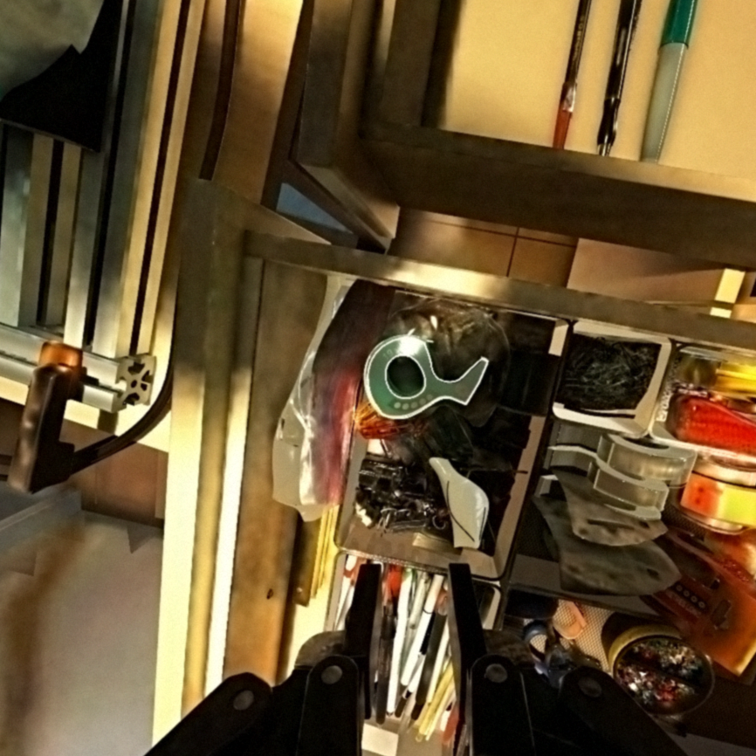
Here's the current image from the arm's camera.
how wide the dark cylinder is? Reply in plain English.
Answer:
A gripper closing on the dark cylinder needs an opening of about 3.6 cm.
